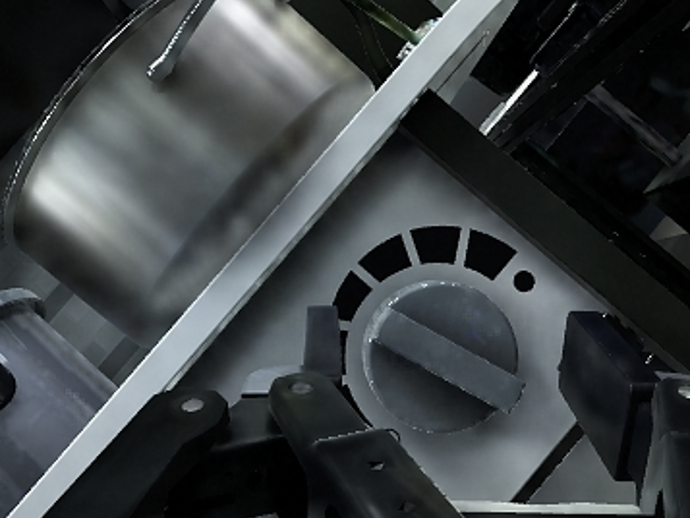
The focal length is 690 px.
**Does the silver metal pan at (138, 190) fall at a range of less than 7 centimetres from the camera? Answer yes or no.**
No.

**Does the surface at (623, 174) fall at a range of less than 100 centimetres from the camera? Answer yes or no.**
Yes.

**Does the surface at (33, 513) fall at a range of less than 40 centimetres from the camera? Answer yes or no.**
Yes.

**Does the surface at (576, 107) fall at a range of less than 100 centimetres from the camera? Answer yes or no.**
Yes.

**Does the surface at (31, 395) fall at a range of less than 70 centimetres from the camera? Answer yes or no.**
Yes.

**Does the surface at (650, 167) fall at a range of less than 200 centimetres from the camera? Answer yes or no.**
Yes.

